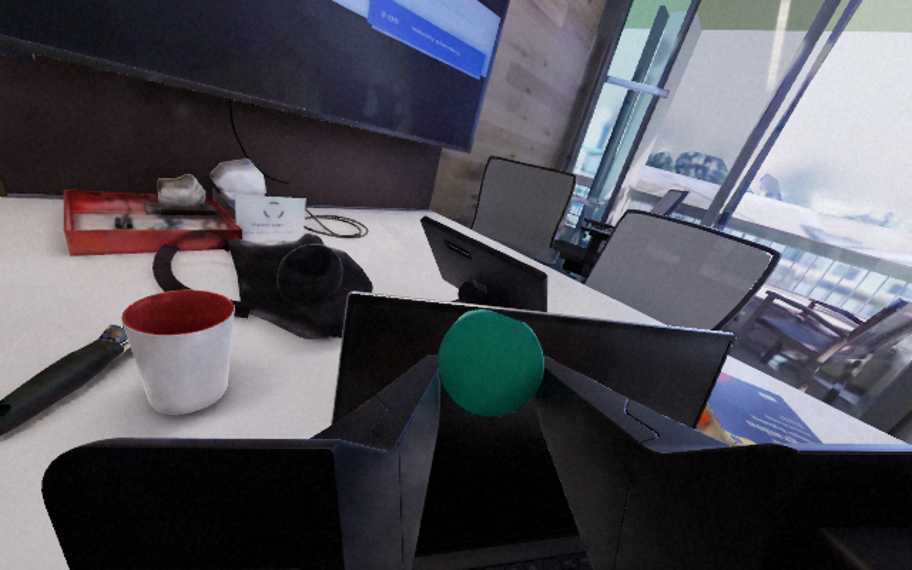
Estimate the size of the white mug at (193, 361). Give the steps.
Physical size ≈ 13.1 cm
Endpoints: (170, 290), (208, 406)
Size in the image = √((208 - 170)² + (406 - 290)²) = 122 px
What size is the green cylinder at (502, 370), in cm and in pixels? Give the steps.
Physical size ≈ 2.9 cm
Endpoints: (440, 346), (539, 384)
Size in the image = √((539 - 440)² + (384 - 346)²) = 106 px
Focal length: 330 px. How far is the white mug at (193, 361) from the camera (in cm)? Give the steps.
Depth = focal length × physical size / size in the image = 330 × 13.1 / 122 = 35.4 cm
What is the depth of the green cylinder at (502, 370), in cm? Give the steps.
Depth = focal length × physical size / size in the image = 330 × 2.9 / 106 = 9.0 cm
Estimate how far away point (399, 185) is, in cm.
135.1
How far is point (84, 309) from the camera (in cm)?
44.7
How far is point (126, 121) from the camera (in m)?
0.748
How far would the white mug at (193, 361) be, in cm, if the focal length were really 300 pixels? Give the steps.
Depth = focal length × physical size / size in the image = 300 × 13.1 / 122 = 32.2 cm
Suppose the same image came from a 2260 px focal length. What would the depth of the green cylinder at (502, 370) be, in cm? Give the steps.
Depth = focal length × physical size / size in the image = 2260 × 2.9 / 106 = 61.8 cm
